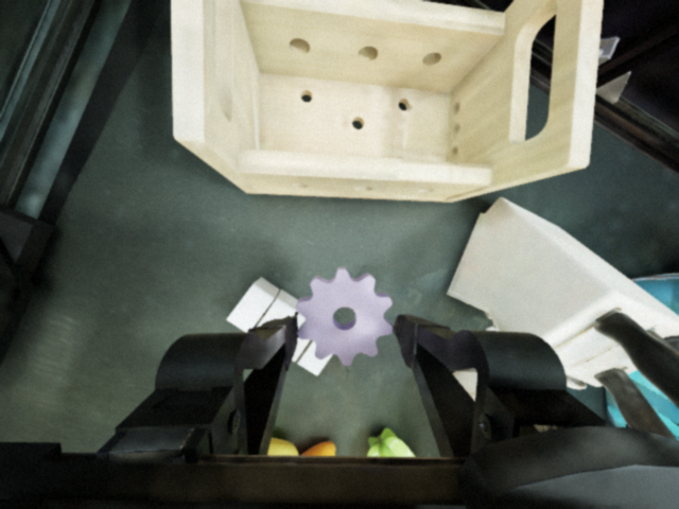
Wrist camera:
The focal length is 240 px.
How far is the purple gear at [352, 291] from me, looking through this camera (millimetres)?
Around 131 millimetres.
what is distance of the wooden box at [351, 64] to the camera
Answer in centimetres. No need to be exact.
20 centimetres or so.
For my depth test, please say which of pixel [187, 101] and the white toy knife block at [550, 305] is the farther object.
My answer is the white toy knife block at [550, 305].
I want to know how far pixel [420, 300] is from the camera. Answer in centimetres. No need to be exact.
Approximately 26 centimetres.
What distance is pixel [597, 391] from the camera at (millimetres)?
Depth: 295 millimetres.
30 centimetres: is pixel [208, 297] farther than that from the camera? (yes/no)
No
